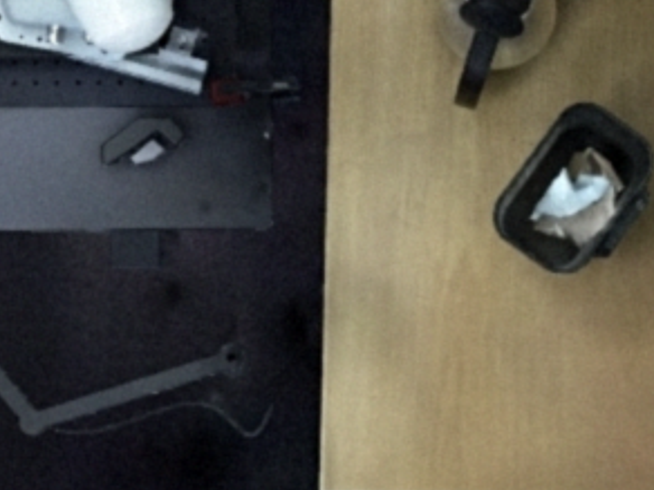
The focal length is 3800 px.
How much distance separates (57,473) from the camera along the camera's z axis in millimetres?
5297

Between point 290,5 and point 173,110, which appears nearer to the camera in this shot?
point 173,110

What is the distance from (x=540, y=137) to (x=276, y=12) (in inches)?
34.38

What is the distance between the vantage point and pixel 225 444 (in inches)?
208.51

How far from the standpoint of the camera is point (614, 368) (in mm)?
4530

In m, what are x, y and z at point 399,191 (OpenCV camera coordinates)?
(0.087, -0.064, 4.548)

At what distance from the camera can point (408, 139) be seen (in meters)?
4.55

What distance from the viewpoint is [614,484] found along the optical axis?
452.1cm

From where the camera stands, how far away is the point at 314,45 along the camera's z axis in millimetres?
5331

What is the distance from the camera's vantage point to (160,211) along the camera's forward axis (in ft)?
15.04

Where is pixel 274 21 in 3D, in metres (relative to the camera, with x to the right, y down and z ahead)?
(-0.074, -0.314, 5.334)

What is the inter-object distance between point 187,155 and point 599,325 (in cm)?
53.7

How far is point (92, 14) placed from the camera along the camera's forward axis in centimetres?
416.9

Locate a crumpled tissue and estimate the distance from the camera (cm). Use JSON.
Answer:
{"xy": [574, 198], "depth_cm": 441.7}

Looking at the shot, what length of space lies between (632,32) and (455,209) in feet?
0.99

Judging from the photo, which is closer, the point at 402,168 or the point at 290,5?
the point at 402,168

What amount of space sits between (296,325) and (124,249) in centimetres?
27.3
